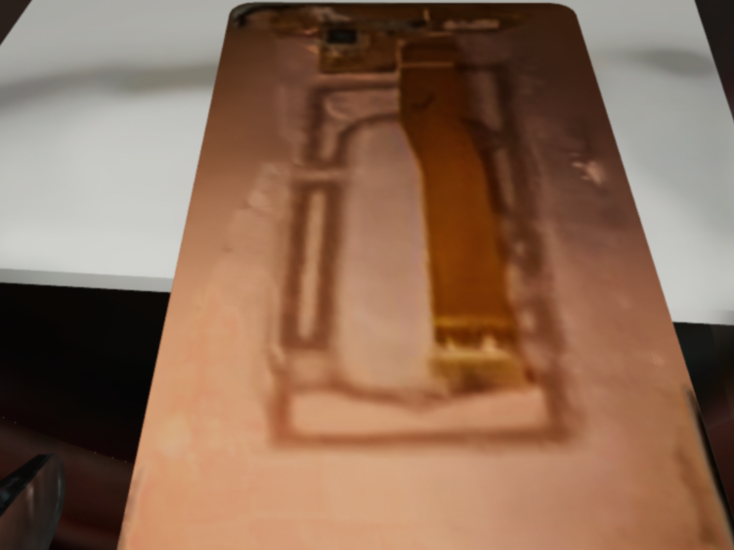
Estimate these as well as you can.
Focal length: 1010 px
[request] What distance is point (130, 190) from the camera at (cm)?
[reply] ~17.2 centimetres
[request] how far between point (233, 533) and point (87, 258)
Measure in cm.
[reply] ~5.9 centimetres
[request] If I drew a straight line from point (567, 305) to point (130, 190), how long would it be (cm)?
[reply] ~7.6 centimetres
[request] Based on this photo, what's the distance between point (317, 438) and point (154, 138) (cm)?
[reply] ~7.7 centimetres
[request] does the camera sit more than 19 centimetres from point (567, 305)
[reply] No
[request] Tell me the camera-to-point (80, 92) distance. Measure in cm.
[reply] ~19.4 centimetres
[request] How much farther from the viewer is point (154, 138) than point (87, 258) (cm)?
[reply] ~2.4 centimetres
